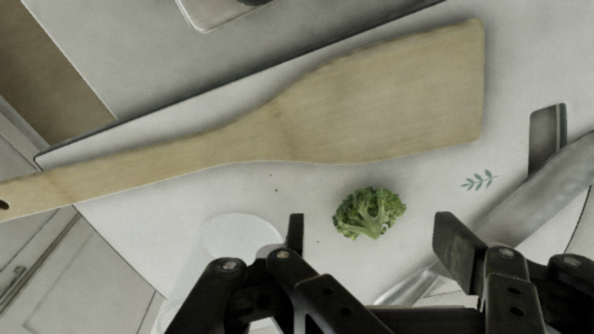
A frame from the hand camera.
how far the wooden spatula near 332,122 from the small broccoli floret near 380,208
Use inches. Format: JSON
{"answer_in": 2.2}

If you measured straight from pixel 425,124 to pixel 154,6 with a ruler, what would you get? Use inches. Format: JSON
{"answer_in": 5.6}

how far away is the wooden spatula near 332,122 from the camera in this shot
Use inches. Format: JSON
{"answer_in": 6.4}

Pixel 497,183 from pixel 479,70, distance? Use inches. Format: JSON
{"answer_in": 3.2}

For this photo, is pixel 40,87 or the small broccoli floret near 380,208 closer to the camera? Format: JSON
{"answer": "small broccoli floret near 380,208"}

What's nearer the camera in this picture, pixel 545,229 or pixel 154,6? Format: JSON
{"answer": "pixel 154,6"}

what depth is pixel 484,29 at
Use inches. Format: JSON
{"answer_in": 5.6}

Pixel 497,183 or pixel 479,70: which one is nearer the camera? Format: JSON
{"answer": "pixel 479,70"}

